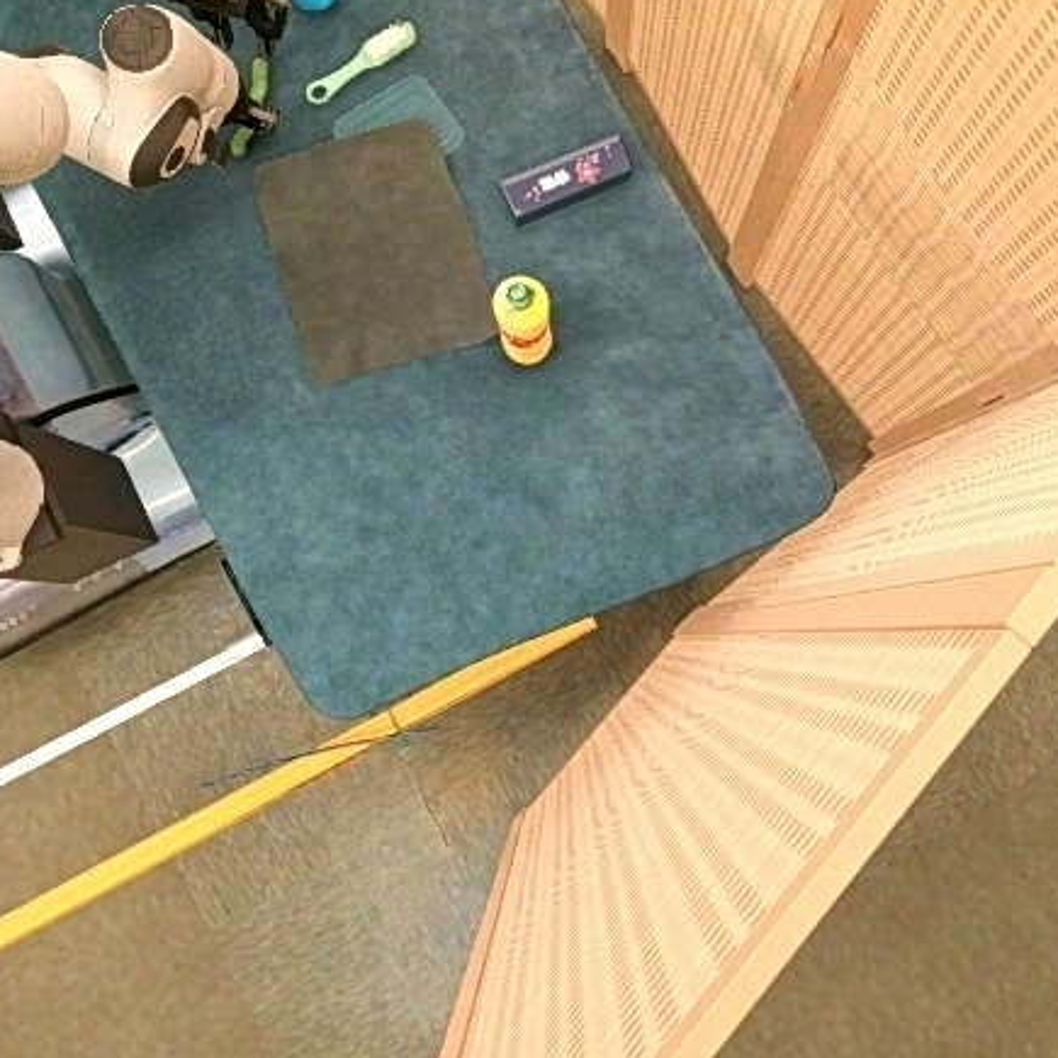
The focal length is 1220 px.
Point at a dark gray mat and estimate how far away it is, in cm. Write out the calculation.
Position in the image: (370, 251)
Edges: (343, 139), (408, 362)
Apparent span = √((408 − 343)² + (362 − 139)²) = 232 px
Actual span ≈ 29.5 cm
Depth = focal length × actual span ÷ apparent span = 1220 × 29.5 ÷ 232 = 155.1 cm
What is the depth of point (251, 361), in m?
1.507
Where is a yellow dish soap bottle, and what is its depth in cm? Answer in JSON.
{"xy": [524, 327], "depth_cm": 133.9}
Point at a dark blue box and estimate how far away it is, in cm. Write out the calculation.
Position in the image: (597, 169)
Edges: (506, 205), (629, 155)
Apparent span = √((629 − 506)² + (205 − 155)²) = 133 px
Actual span ≈ 16.7 cm
Depth = focal length × actual span ÷ apparent span = 1220 × 16.7 ÷ 133 = 153.2 cm
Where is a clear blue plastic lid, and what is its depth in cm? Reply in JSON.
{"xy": [390, 110], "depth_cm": 155.2}
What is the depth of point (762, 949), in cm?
51.7
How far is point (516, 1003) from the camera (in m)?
0.905
